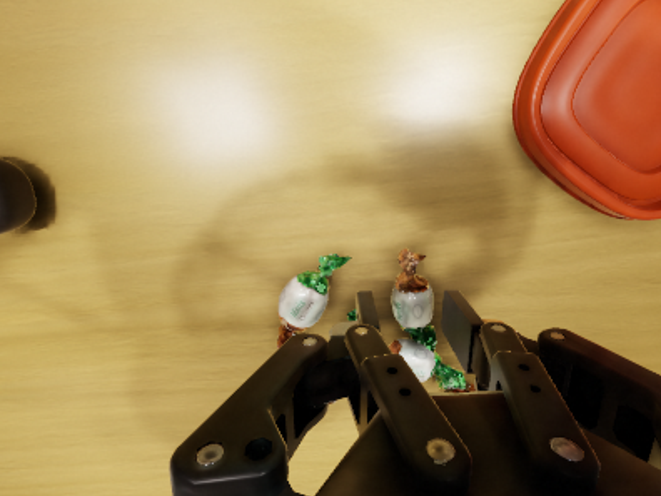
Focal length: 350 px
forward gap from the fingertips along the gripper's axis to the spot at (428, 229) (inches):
0.8
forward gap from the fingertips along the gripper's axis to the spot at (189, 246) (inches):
0.8
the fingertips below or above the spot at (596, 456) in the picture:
above
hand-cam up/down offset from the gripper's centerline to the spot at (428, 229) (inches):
1.3 up
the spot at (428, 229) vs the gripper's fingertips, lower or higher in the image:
higher
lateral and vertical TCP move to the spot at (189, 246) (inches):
4.3 to the left and 1.1 up
